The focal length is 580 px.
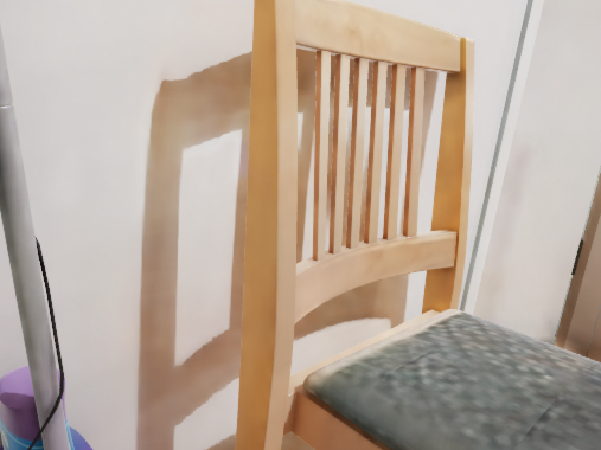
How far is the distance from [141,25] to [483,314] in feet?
5.06

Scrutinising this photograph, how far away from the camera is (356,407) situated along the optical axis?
0.62m

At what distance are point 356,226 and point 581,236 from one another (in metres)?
1.35

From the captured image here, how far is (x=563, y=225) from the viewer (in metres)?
1.84

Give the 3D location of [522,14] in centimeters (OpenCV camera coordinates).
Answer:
(38.2, -36.3, 101.0)

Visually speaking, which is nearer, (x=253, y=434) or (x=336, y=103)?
(x=253, y=434)

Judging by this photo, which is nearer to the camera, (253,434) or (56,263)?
(56,263)

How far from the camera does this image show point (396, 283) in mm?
1027

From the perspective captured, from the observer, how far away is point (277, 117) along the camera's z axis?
0.58 meters

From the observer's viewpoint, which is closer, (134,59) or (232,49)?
(134,59)

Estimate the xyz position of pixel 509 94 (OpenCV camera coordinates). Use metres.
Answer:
(0.372, -0.234, 1.046)

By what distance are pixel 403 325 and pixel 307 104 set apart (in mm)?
371

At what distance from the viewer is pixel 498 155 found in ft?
3.51

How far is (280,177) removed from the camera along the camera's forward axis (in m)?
0.59

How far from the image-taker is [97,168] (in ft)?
2.03

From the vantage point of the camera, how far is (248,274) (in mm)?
633

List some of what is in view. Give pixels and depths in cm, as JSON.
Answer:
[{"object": "wooden chair", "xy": [522, 406], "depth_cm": 62.1}, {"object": "mop", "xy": [17, 399], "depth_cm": 51.2}]

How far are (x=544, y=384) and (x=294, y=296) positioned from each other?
0.31m
